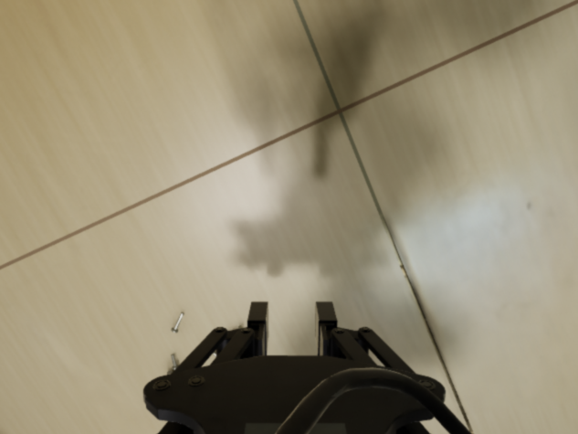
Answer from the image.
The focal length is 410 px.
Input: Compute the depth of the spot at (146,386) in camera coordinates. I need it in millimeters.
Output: 124 millimeters.
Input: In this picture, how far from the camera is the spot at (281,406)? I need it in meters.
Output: 0.116 meters.
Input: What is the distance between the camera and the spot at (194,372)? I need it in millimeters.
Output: 132 millimeters.
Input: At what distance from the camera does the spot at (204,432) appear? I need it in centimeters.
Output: 10.6 centimeters.
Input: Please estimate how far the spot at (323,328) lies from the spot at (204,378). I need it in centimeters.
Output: 5.8 centimeters.
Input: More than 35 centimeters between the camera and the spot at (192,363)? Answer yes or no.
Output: No.
